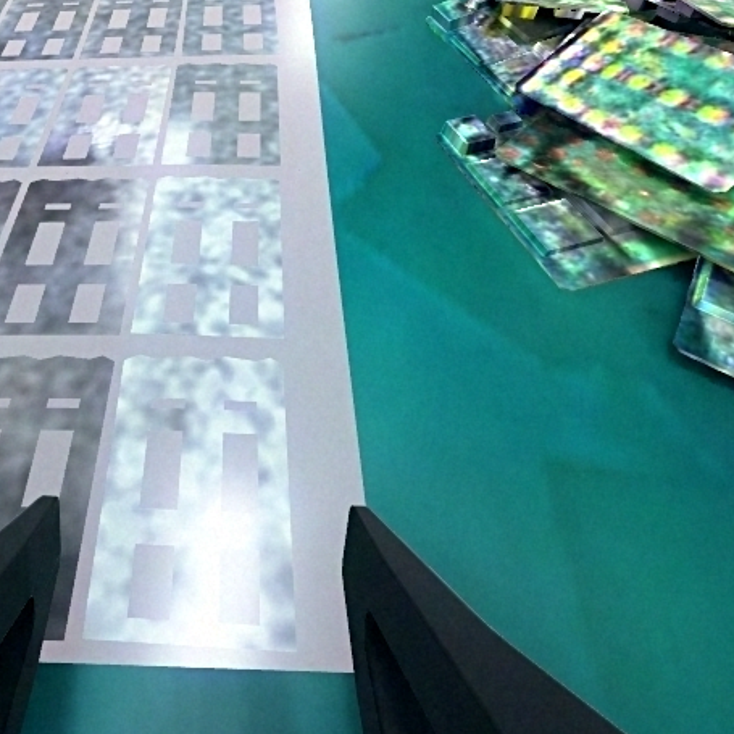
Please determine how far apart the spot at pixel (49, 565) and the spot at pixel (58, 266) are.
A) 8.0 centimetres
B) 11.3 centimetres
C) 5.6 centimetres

A

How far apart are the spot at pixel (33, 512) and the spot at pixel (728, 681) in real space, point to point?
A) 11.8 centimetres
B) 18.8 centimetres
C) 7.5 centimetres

A

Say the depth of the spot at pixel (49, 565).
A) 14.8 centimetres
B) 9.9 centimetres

B

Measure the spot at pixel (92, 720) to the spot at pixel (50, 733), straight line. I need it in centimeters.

0.7 centimetres

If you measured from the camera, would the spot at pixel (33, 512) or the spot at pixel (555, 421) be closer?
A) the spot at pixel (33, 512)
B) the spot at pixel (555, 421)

A

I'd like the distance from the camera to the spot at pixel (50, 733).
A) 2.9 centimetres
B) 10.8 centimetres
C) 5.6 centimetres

B

